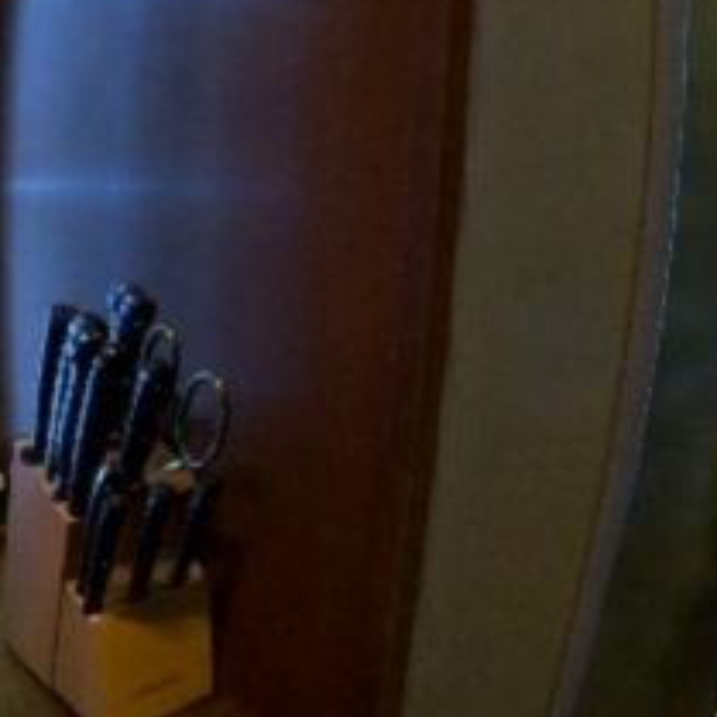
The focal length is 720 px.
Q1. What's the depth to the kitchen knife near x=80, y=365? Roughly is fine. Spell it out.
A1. thirty-nine centimetres

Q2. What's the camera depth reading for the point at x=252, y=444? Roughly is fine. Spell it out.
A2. forty-eight centimetres

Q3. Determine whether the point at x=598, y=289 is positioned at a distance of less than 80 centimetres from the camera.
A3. yes

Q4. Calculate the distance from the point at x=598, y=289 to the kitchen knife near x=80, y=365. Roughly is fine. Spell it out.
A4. twenty-eight centimetres

